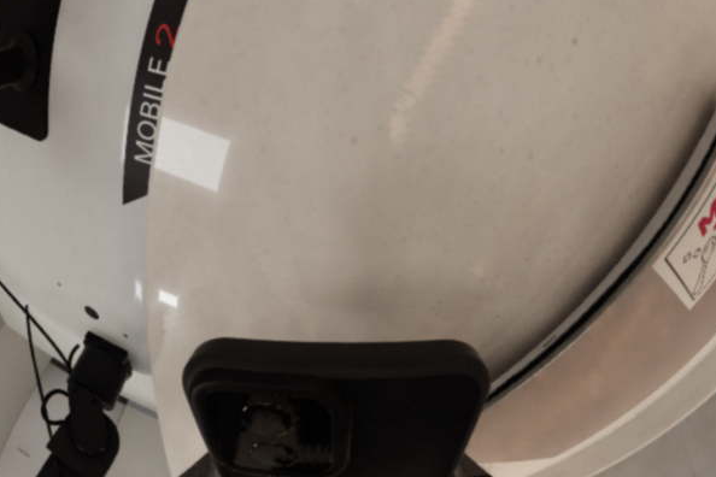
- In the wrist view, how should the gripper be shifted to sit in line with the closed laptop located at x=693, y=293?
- 208 millimeters to the right, 44 millimeters up
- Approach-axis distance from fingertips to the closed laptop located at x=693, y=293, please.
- 20 millimeters
